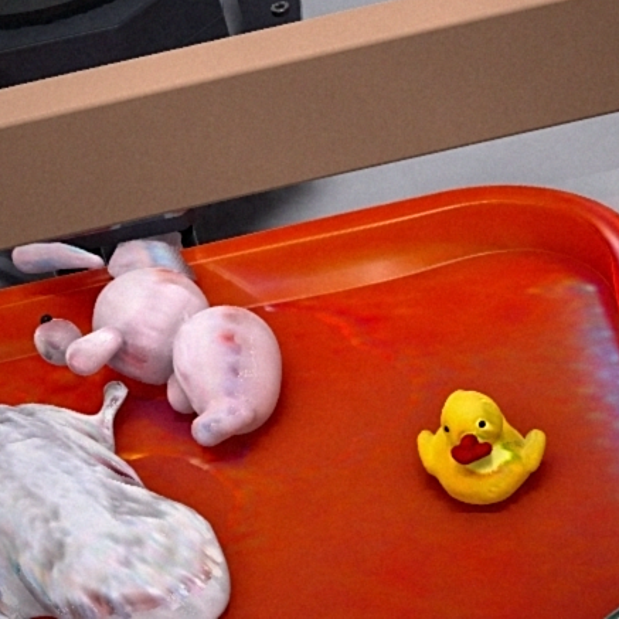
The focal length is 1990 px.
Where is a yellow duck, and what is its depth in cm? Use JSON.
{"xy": [469, 419], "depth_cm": 54.2}
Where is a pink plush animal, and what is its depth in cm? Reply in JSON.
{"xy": [145, 298], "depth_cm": 60.9}
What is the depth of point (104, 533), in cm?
55.1
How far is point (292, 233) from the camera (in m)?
0.65
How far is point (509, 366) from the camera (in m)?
0.60
